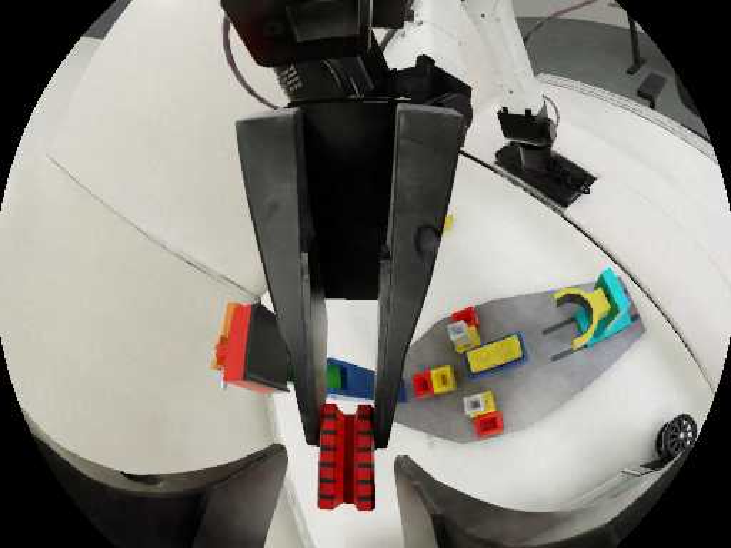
How far is pixel (567, 273) from me, looking through this camera? [millimetres]
305
What's the distance from my viewpoint to the yellow c-shaped hook at (593, 303)? [millimetres]
178
Checking: how far is pixel (566, 358) from my camera right now? [millimetres]
249
Does pixel (497, 386) lie farther from the camera than pixel (471, 270)?
Nope
Distance of pixel (400, 341) from the lens? [millimetres]
79
Estimate how far pixel (497, 386) lies from the yellow c-shaped hook at (593, 303) in the physical scene. [millimetres]
172
Work out how far pixel (417, 43) is from the camera's viewpoint. [millimetres]
141
Looking at this photo, what's the depth of pixel (516, 394)? [millimetres]
270
